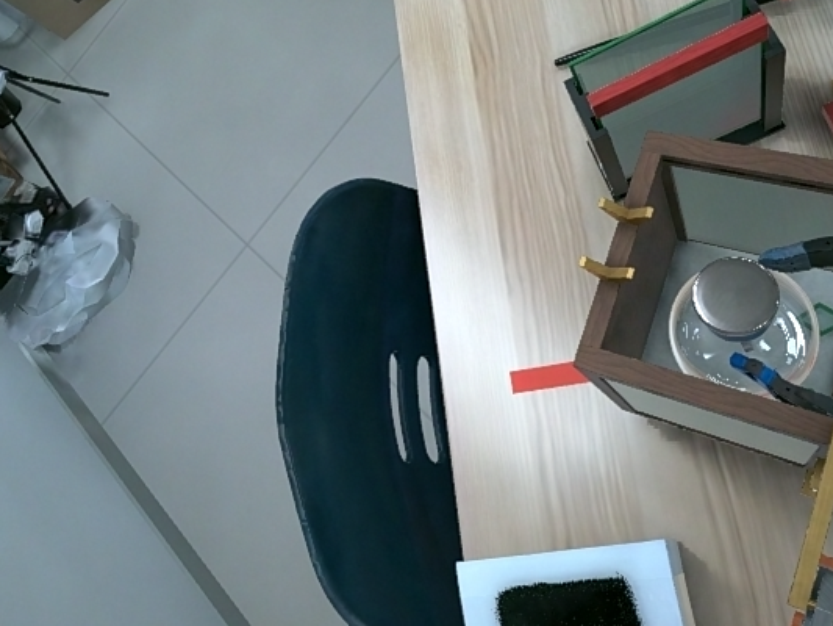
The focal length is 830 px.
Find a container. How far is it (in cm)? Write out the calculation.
Position in the image: (750, 302)
Edge pixels: (705, 266), (767, 328)
Size in the image = sqrt((767 - 705)^2 + (328 - 266)^2) = 88 px
Real size ≈ 4.8 cm
Depth = focal length * real size / size in the image = 830 * 4.8 / 88 = 45.3 cm
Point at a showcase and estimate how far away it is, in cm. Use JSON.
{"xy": [741, 215], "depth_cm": 56.3}
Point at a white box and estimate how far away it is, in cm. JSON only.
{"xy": [655, 564], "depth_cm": 58.1}
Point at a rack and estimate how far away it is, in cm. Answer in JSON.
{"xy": [774, 86], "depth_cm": 63.7}
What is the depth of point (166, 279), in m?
1.858
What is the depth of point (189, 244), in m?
1.858
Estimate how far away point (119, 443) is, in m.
1.783
